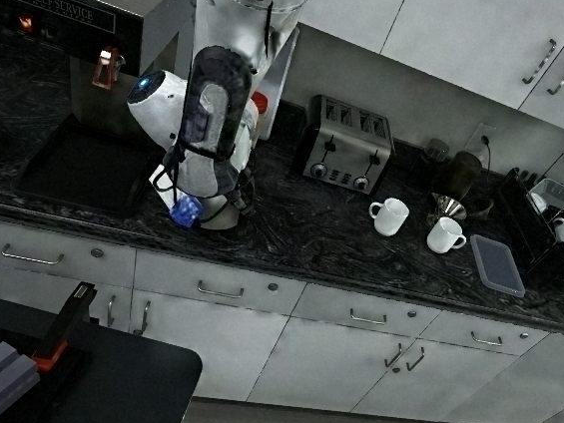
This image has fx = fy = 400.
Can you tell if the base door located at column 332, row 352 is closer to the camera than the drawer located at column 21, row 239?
nope

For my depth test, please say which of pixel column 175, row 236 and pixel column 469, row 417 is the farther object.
Of pixel column 175, row 236 and pixel column 469, row 417, the one with the larger depth is pixel column 469, row 417.

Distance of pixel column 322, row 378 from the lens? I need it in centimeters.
Seen from the camera, pixel column 322, row 378 lies at a depth of 136.3cm.

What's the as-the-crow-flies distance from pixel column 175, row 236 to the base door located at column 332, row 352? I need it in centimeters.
A straight line from pixel column 175, row 236 to the base door located at column 332, row 352 would be 62.1cm long.

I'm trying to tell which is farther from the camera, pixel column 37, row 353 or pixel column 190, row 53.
Of the two, pixel column 37, row 353 and pixel column 190, row 53, the farther is pixel column 190, row 53.

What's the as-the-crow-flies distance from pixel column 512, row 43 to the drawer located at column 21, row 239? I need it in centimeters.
distance from pixel column 512, row 43 to the drawer located at column 21, row 239 is roughly 117.5cm

